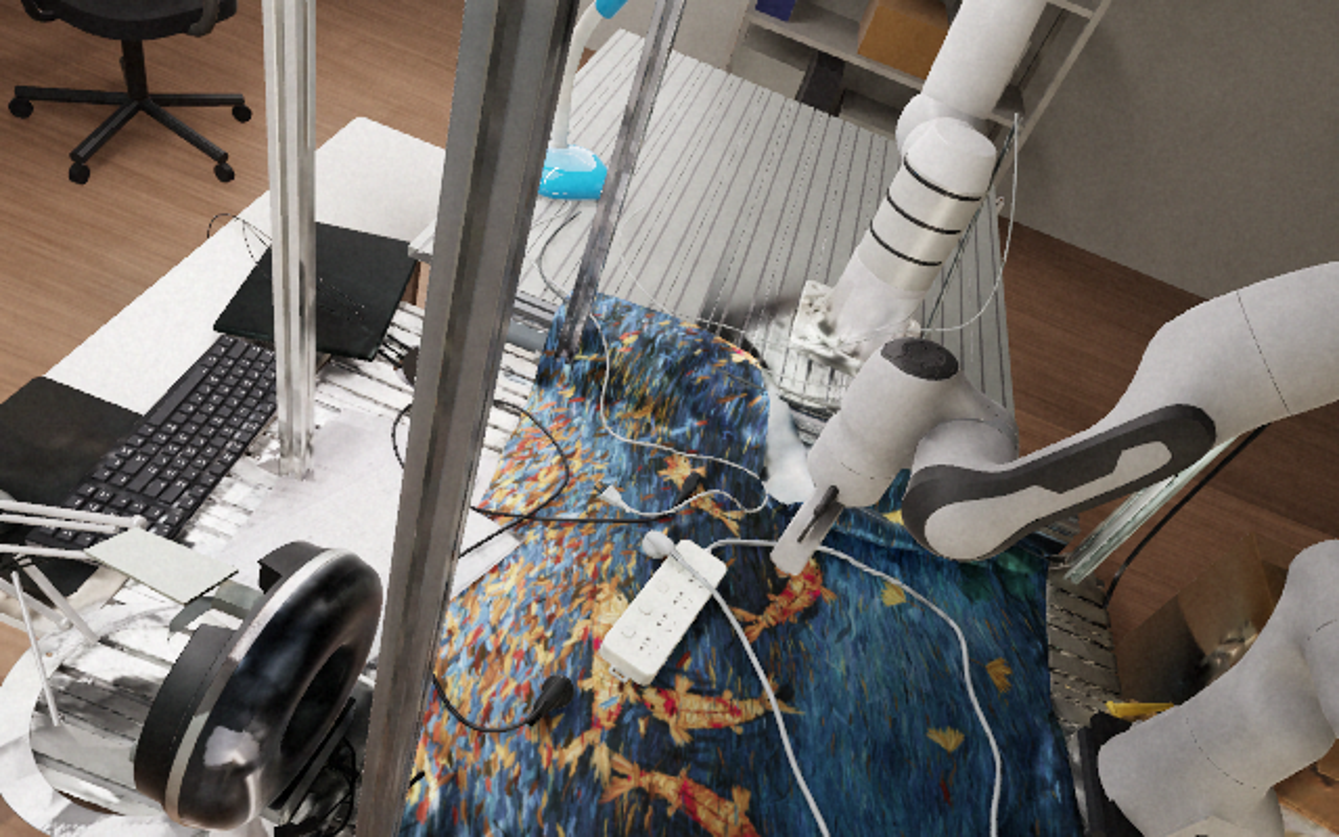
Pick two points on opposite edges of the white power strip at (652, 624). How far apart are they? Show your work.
Physical size ≈ 7.3 cm
Opposite edges: (629, 607), (677, 643)
Size in the image = √((677 - 629)² + (643 - 607)²) = 60 px
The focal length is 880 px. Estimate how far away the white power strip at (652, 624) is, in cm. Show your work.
Depth = focal length × physical size / size in the image = 880 × 7.3 / 60 = 107.1 cm
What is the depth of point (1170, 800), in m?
0.998
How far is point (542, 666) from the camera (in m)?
1.013
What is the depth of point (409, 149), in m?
1.720
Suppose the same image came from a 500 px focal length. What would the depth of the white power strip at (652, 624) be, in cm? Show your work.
Depth = focal length × physical size / size in the image = 500 × 7.3 / 60 = 60.8 cm
